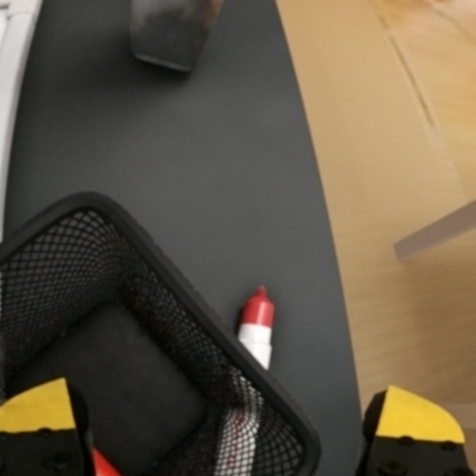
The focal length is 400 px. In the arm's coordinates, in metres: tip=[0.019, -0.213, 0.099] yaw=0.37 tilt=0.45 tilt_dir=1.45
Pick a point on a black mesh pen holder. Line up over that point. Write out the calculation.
Black mesh pen holder: pixel (90, 354)
Spot straight below the gripper: (200, 385)
Error right in the picture: about -0.050 m
Error up in the picture: about 0.013 m
Picture right, in the arm's axes = (cos(yaw), sin(yaw)) = (cos(0.37), sin(0.37)) = (0.932, 0.362)
Picture up, in the arm's axes = (-sin(yaw), cos(yaw)) = (-0.362, 0.932)
Move = error right * picture right + error up * picture up = -0.050 * (0.932, 0.362) + 0.013 * (-0.362, 0.932) = (-0.051, -0.006) m
Goal = tip + move = (0.019, -0.213) + (-0.051, -0.006) = (-0.032, -0.219) m
Length of the move = sqrt((-0.051)^2 + (-0.006)^2) = 0.051 m
Lined up already (within 0.02 m)? 0.051 >= 0.02, so no
